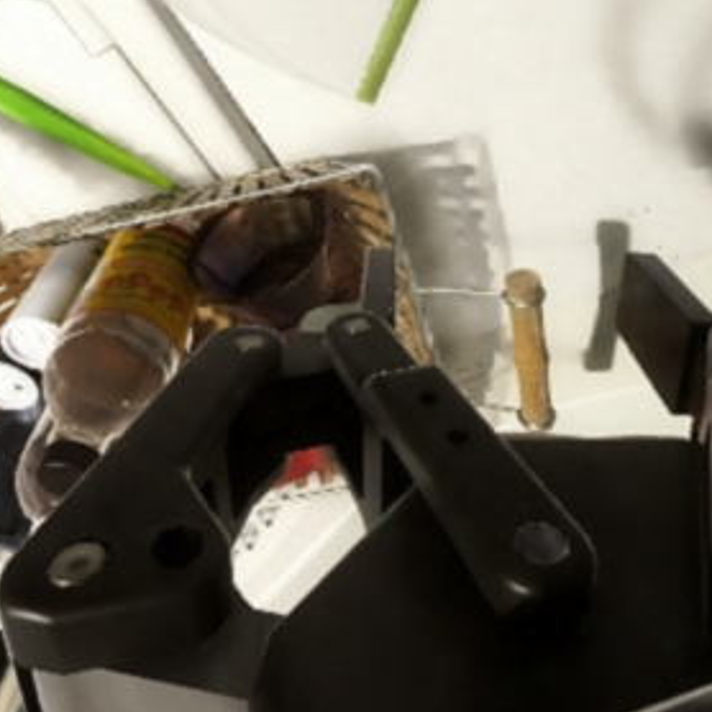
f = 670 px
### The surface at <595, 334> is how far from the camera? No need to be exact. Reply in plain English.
The depth is 50 cm.

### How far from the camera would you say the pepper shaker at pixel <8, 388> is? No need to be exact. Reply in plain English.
It's roughly 44 cm from the lens.

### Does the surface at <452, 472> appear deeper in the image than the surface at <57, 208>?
No.

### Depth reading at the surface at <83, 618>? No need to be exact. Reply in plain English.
It's about 8 cm away.

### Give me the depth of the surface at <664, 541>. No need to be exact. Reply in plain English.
8 cm.

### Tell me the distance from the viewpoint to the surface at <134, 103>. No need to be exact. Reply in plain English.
I'd say 40 cm.

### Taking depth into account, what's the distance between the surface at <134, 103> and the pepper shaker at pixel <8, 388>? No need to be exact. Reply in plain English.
They're about 19 cm apart.

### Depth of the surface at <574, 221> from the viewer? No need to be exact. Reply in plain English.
Roughly 46 cm.

